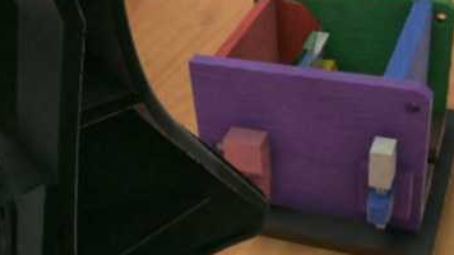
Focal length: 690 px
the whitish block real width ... 1.4 centimeters.
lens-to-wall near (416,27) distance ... 42.6 centimeters.
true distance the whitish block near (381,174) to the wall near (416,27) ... 10.4 centimeters.
